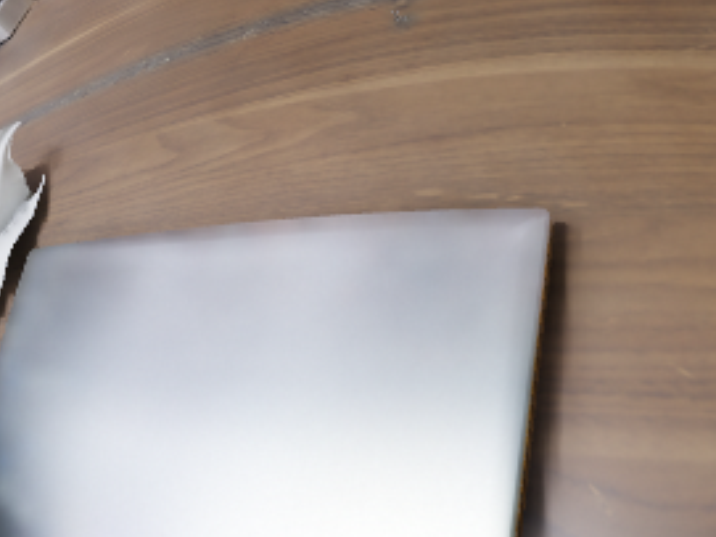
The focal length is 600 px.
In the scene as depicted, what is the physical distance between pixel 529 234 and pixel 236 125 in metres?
0.209

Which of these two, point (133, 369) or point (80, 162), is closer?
point (133, 369)

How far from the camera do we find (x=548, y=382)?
0.202 metres

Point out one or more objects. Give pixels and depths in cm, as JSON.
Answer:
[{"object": "laptop", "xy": [268, 482], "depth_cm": 21.9}, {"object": "power strip", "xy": [1, 22], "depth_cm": 72.9}]

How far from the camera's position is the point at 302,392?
0.228m

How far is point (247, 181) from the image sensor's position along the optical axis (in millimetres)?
324

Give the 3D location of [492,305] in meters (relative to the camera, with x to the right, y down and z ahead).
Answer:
(0.047, 0.013, 0.206)

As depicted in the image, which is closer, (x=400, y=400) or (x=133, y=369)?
(x=400, y=400)

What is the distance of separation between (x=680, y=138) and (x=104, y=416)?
11.65 inches

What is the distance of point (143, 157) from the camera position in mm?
389

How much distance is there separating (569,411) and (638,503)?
1.61 inches

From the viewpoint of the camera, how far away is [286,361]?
0.779 feet

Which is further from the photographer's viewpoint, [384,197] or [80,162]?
[80,162]

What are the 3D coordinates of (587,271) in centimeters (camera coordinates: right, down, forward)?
(8.6, 0.0, 21.2)

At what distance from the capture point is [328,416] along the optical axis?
21.8 centimetres

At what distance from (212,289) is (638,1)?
249mm

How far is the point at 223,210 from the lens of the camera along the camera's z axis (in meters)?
0.323

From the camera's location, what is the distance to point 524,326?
0.647 feet
